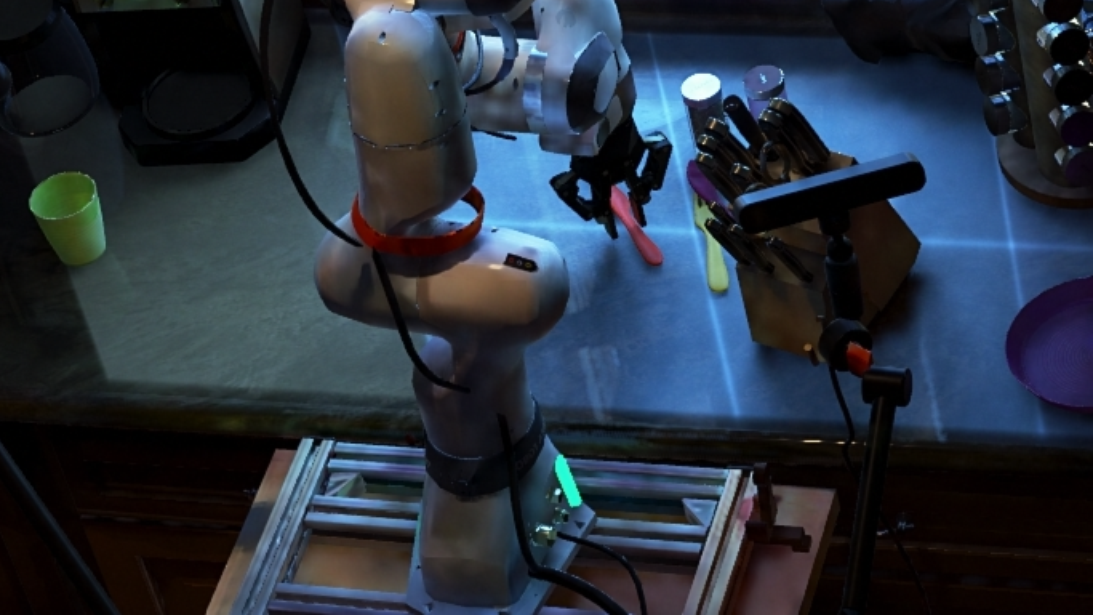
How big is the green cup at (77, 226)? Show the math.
True size ≈ 10.5 cm
Opposite edges: (52, 176), (95, 261)
Apparent size = sqrt((95 - 52)^2 + (261 - 176)^2) = 95 px
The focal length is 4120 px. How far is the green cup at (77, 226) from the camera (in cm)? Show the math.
Depth = focal length * true size / apparent size = 4120 * 10.5 / 95 = 455.4 cm
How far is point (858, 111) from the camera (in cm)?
450.6
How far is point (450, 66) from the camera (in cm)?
379.8
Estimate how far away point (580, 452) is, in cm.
424.4
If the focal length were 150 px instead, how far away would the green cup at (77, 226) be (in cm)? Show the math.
Depth = focal length * true size / apparent size = 150 * 10.5 / 95 = 16.6 cm
